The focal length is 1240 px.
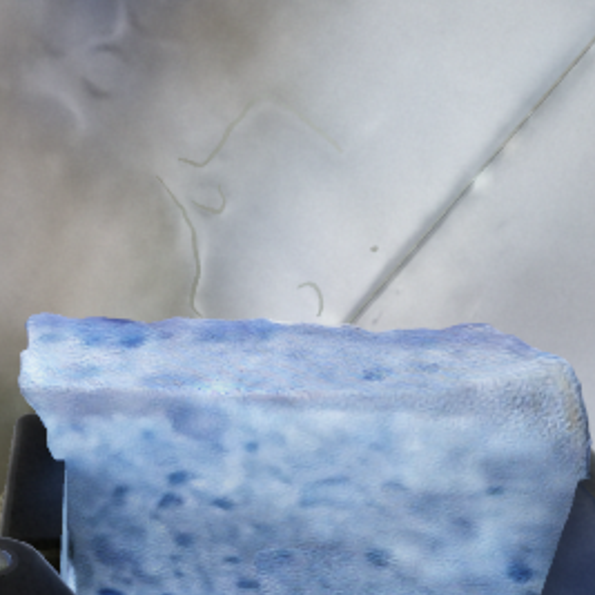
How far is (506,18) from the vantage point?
0.383 metres

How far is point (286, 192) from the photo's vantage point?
0.394 m

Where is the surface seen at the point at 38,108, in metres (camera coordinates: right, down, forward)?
(-0.078, -0.057, 0.367)

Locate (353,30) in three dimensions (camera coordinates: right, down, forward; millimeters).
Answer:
(16, -80, 375)

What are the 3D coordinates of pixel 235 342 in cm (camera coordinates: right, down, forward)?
(-0.8, 0.5, 14.8)

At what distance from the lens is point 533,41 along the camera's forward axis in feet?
1.272

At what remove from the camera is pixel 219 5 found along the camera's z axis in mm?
364

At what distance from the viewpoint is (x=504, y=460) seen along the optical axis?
5.77 inches

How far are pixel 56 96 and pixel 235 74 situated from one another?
0.054 metres

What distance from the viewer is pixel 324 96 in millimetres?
383

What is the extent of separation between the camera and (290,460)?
0.143 metres

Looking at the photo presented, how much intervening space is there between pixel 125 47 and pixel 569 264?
0.462 ft

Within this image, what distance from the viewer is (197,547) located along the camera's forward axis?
0.150 meters

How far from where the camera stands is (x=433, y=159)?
39.9 centimetres
